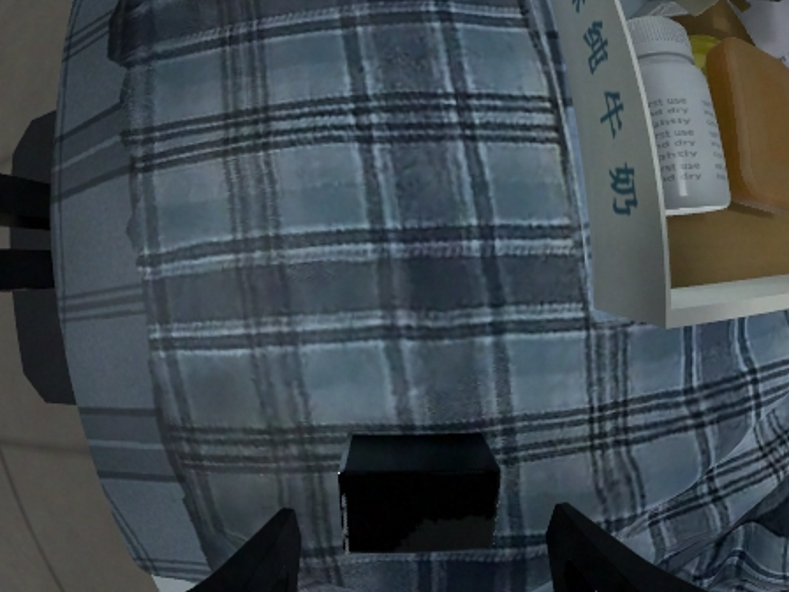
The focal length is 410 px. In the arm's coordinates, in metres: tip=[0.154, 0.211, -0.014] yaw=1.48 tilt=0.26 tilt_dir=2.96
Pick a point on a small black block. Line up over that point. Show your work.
Small black block: pixel (423, 501)
Spot straight below the gripper: (423, 510)
Offset right in the picture: about 0.000 m
Offset up in the picture: about 0.003 m
Picture right, in the arm's axes = (cos(yaw), sin(yaw)) = (cos(1.48), sin(1.48)) = (0.091, 0.996)
Picture up, in the arm's axes = (-sin(yaw), cos(yaw)) = (-0.996, 0.091)
Move = offset right * picture right + offset up * picture up = 0.000 * (0.091, 0.996) + 0.003 * (-0.996, 0.091) = (-0.003, 0.000) m
Target = tip + move = (0.154, 0.211) + (-0.003, 0.000) = (0.151, 0.211) m
Length of the move = sqrt((-0.003)^2 + 0.000^2) = 0.003 m
Lined up already (within 0.02 m)? 0.003 < 0.02, so yes
